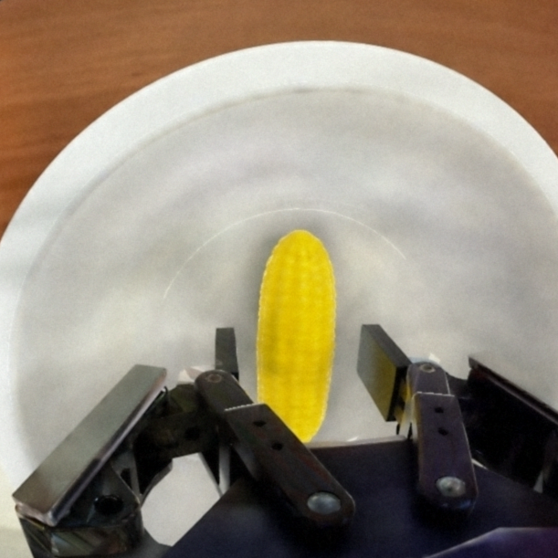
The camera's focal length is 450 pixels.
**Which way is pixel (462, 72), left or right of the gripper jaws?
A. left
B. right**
B.

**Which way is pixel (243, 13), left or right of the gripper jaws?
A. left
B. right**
A.

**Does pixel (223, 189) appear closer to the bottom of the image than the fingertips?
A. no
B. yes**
A.

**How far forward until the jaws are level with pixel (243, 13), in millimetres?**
18 millimetres

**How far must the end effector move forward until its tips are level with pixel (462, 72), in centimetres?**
1.9 centimetres

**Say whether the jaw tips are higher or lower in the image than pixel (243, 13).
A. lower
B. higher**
A.

